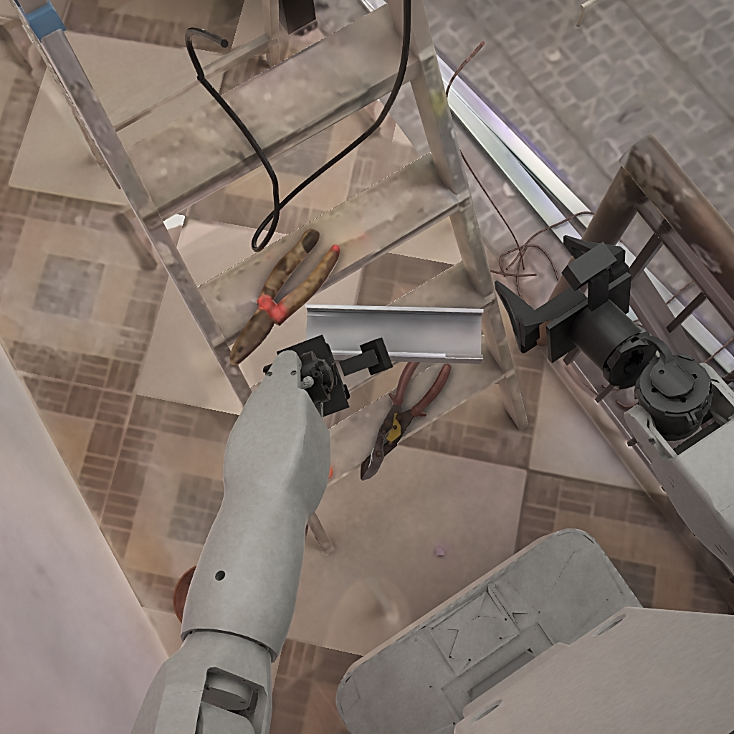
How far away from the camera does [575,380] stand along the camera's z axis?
173.0cm

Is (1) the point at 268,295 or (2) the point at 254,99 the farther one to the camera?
(1) the point at 268,295

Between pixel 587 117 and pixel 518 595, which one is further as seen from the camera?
pixel 587 117

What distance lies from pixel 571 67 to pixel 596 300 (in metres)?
1.26

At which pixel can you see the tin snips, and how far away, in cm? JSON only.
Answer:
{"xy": [371, 464], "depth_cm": 146.8}

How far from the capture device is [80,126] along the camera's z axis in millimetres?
1562

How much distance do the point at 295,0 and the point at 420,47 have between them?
1076mm

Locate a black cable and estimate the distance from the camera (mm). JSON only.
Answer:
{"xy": [188, 42], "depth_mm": 810}

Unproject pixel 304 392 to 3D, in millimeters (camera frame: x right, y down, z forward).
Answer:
(-69, 28, 942)

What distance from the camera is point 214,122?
920 millimetres

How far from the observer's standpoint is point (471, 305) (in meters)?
1.32

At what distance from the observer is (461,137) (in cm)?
188.7

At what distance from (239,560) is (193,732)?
0.16 m

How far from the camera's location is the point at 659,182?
3.328 ft

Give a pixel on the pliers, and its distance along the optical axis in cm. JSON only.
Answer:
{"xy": [270, 313], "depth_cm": 107.7}

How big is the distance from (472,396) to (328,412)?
0.45 m

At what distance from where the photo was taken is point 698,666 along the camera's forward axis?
44.2cm

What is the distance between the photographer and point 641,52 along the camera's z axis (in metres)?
1.92

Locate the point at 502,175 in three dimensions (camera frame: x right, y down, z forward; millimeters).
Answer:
(294, -415, 1861)

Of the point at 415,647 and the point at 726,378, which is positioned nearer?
the point at 726,378

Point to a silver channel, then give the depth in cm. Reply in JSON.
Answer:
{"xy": [519, 178], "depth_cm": 184.6}
